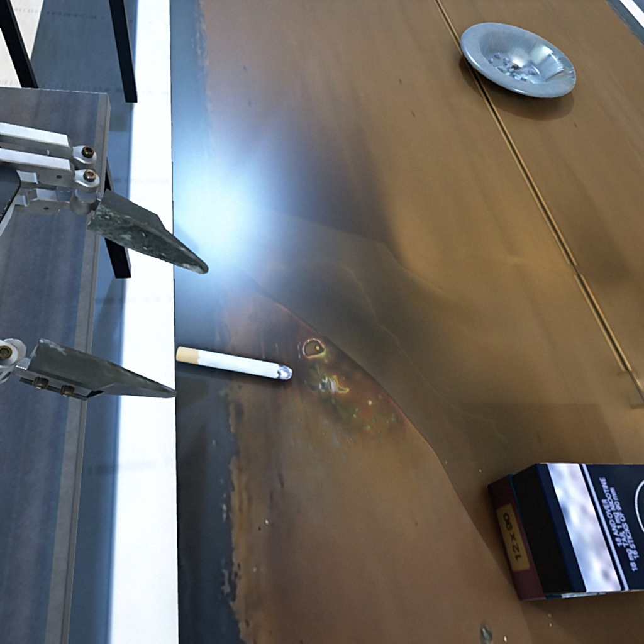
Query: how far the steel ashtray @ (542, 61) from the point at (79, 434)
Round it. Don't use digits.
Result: Sixty-five centimetres
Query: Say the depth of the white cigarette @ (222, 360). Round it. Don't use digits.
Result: Twenty-eight centimetres
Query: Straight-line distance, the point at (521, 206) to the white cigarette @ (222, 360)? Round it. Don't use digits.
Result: Twenty-nine centimetres
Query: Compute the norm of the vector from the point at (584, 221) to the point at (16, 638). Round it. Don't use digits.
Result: Sixty-three centimetres
